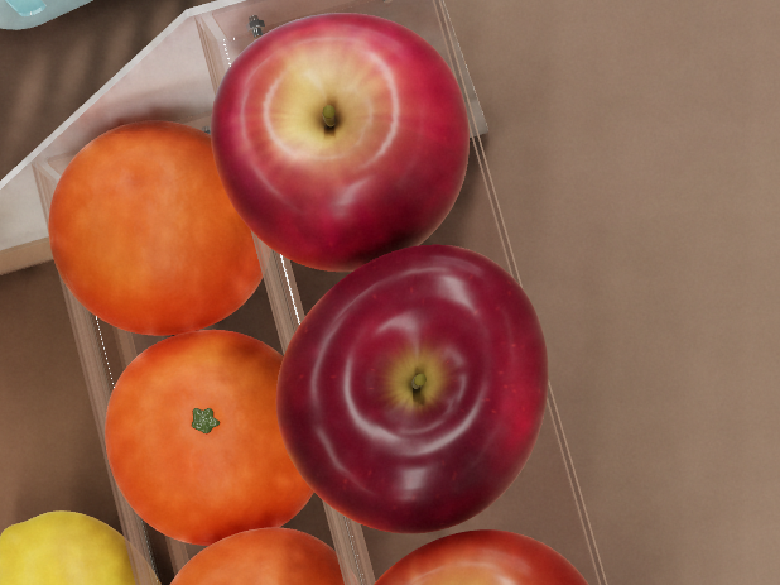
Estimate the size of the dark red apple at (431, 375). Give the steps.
Actual size ≈ 8.4 cm
Endpoints: (315, 492), (521, 286)
Size in pixels = √((521 - 315)² + (492 - 286)²) = 291 px
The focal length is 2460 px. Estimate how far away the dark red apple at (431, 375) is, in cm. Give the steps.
Depth = focal length · actual size / size in pixels = 2460 · 8.4 / 291 = 71.0 cm
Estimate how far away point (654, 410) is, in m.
0.975
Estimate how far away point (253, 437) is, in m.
0.819
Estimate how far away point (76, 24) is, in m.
1.016
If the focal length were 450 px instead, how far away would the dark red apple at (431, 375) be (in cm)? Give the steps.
Depth = focal length · actual size / size in pixels = 450 · 8.4 / 291 = 13.0 cm
